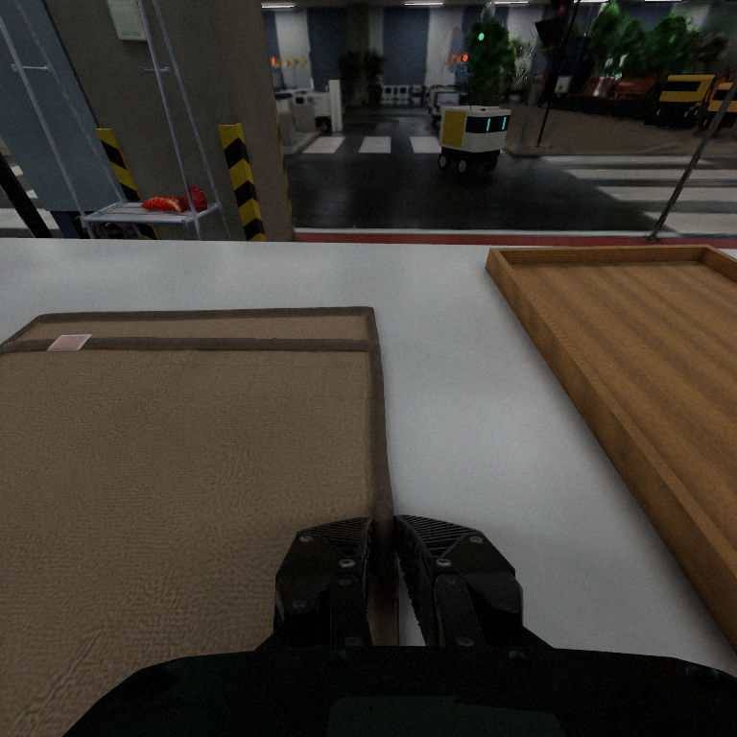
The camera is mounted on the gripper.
If I'm looking through this camera, how far away is pixel (277, 439)? I need it in inches. A rough figure will do. Digits only.

9

How long would a straight line from the wooden tray @ (533, 254) to the rack @ (139, 219) be? I need it in inches. A rough figure will do. Digits only.

72

What depth does the camera see pixel (31, 336) at? I need it in inches. A rough figure will do. Digits only.

12

Guess how far the wooden tray @ (533, 254) is from the lens. I need it in inches. A rough figure will do. Digits only.

15

checking depth order, pixel (377, 557) or the rack @ (139, 219) nearer the camera?

pixel (377, 557)

Depth estimate for pixel (154, 420), please. I need it in inches. A rough figure will do. Digits only.

9

